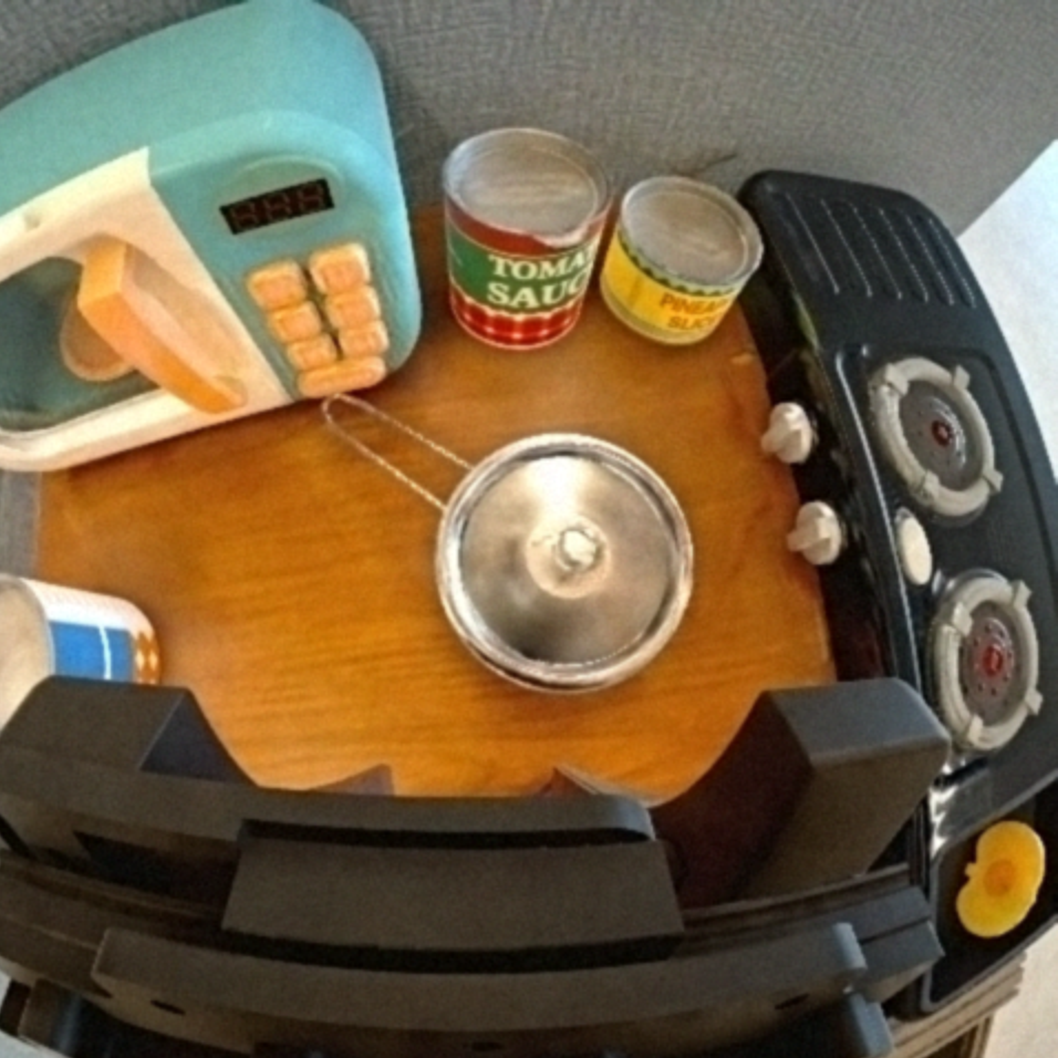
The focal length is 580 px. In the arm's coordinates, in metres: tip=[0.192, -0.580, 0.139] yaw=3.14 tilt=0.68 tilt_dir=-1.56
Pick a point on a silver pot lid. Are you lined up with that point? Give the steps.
Silver pot lid: at (576, 552)
Going straight down, the gripper lands at: (474, 739)
Offset right in the image ≈ 0.036 m
Offset up in the image ≈ 0.071 m
Image right, in the arm's axes = (cos(yaw), sin(yaw)) = (cos(3.14), sin(3.14)) = (-1.000, 0.002)
Image up, in the arm's axes = (-sin(yaw), cos(yaw)) = (-0.002, -1.000)
Move = offset right × image right + offset up × image up = 0.036 × (-1.000, 0.002) + 0.071 × (-0.002, -1.000) = (-0.036, -0.071) m
Goal = tip + move = (0.192, -0.580) + (-0.036, -0.071) = (0.156, -0.651) m
Distance to move = √((-0.036)² + (-0.071)²) = 0.080 m
Lined up (within 0.02 m)? 0.080 ≥ 0.02, so no
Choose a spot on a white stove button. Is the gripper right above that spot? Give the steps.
White stove button: at (908, 532)
Going straight down, the gripper lands at: (474, 739)
Offset right in the image ≈ 0.187 m
Offset up in the image ≈ 0.081 m
Image right, in the arm's axes = (cos(yaw), sin(yaw)) = (cos(3.14), sin(3.14)) = (-1.000, 0.002)
Image up, in the arm's axes = (-sin(yaw), cos(yaw)) = (-0.002, -1.000)
Move = offset right × image right + offset up × image up = 0.187 × (-1.000, 0.002) + 0.081 × (-0.002, -1.000) = (-0.187, -0.081) m
Goal = tip + move = (0.192, -0.580) + (-0.187, -0.081) = (0.005, -0.661) m
Distance to move = √((-0.187)² + (-0.081)²) = 0.204 m
Lined up (within 0.02 m)? 0.204 ≥ 0.02, so no
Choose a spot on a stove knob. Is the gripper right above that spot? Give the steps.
Stove knob: at (824, 547)
Going straight down, the gripper lands at: (474, 739)
Offset right in the image ≈ 0.153 m
Offset up in the image ≈ 0.077 m
Image right, in the arm's axes = (cos(yaw), sin(yaw)) = (cos(3.14), sin(3.14)) = (-1.000, 0.002)
Image up, in the arm's axes = (-sin(yaw), cos(yaw)) = (-0.002, -1.000)
Move = offset right × image right + offset up × image up = 0.153 × (-1.000, 0.002) + 0.077 × (-0.002, -1.000) = (-0.153, -0.077) m
Goal = tip + move = (0.192, -0.580) + (-0.153, -0.077) = (0.039, -0.657) m
Distance to move = √((-0.153)² + (-0.077)²) = 0.171 m
Lined up (within 0.02 m)? 0.171 ≥ 0.02, so no
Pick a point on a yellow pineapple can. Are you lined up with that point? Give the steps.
Yellow pineapple can: at (680, 273)
Going straight down, the gripper lands at: (474, 739)
Offset right in the image ≈ 0.085 m
Offset up in the image ≈ 0.187 m
Image right, in the arm's axes = (cos(yaw), sin(yaw)) = (cos(3.14), sin(3.14)) = (-1.000, 0.002)
Image up, in the arm's axes = (-sin(yaw), cos(yaw)) = (-0.002, -1.000)
Move = offset right × image right + offset up × image up = 0.085 × (-1.000, 0.002) + 0.187 × (-0.002, -1.000) = (-0.085, -0.187) m
Goal = tip + move = (0.192, -0.580) + (-0.085, -0.187) = (0.107, -0.767) m
Distance to move = √((-0.085)² + (-0.187)²) = 0.205 m
Lined up (within 0.02 m)? 0.205 ≥ 0.02, so no
